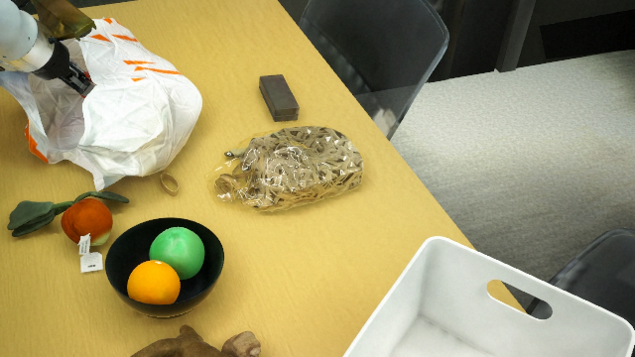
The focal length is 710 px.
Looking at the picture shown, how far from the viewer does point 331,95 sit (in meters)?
1.479

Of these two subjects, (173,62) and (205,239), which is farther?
(173,62)

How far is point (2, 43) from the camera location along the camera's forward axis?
3.557 ft

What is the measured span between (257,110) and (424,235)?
447mm

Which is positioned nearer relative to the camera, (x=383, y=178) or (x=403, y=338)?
(x=403, y=338)

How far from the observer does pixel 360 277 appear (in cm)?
111.0

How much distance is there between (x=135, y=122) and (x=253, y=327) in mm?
405

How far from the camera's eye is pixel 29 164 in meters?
1.260

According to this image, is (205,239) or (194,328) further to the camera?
(205,239)

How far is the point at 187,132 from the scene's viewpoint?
128.5cm

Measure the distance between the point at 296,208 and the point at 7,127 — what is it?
22.81 inches

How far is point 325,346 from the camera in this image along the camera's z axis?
1.009 meters

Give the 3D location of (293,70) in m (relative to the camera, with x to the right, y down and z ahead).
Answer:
(-0.053, -0.235, 1.540)

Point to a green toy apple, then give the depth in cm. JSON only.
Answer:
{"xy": [176, 247], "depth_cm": 102.8}

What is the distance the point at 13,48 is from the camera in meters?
1.110

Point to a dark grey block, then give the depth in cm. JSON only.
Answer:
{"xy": [274, 98], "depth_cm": 140.3}

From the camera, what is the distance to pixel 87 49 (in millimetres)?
1265

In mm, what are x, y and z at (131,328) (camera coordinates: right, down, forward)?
(-266, 215, 1011)

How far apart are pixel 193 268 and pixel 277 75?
22.04 inches
